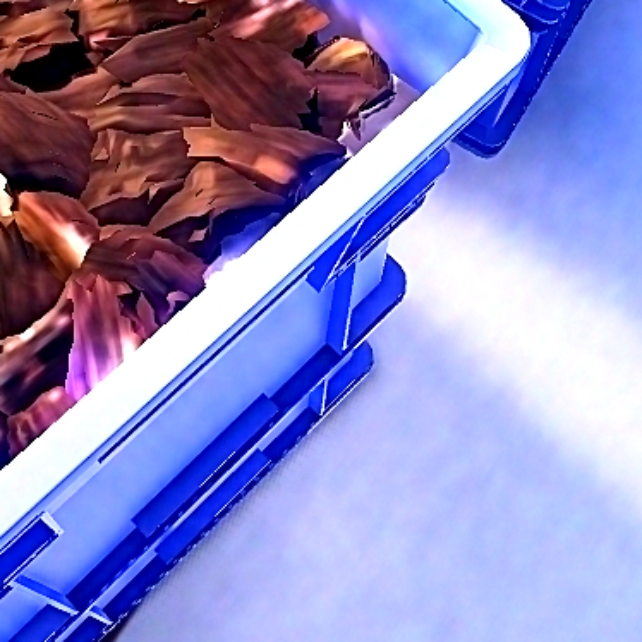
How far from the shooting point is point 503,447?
3.298ft

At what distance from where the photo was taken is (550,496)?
3.265 ft

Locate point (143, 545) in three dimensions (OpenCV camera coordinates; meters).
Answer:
(-0.121, 0.151, 0.751)

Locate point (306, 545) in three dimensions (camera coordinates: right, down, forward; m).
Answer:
(-0.013, 0.195, 0.967)

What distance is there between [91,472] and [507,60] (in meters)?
0.279

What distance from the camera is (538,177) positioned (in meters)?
1.087

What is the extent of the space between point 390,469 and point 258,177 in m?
0.531

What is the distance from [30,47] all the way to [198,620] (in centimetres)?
56.5

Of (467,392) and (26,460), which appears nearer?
(26,460)

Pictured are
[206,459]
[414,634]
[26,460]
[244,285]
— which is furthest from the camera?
[414,634]

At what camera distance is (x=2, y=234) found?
19.66 inches

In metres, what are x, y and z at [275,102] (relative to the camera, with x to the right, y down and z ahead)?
(-0.022, -0.108, 0.531)

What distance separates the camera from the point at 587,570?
0.979 meters

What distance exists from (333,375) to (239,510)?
145 millimetres

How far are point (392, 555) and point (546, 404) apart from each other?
0.200 meters

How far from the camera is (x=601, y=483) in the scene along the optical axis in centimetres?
100.2

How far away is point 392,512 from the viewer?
0.981 meters

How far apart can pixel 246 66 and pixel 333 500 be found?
0.527 meters

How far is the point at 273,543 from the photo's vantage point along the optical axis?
38.02 inches

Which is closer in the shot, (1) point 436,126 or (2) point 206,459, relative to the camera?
(1) point 436,126

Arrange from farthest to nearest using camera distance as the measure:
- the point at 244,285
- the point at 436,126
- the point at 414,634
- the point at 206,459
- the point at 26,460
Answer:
the point at 414,634, the point at 206,459, the point at 436,126, the point at 244,285, the point at 26,460

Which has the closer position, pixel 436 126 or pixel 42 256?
pixel 436 126

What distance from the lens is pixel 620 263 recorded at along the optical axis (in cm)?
106.6
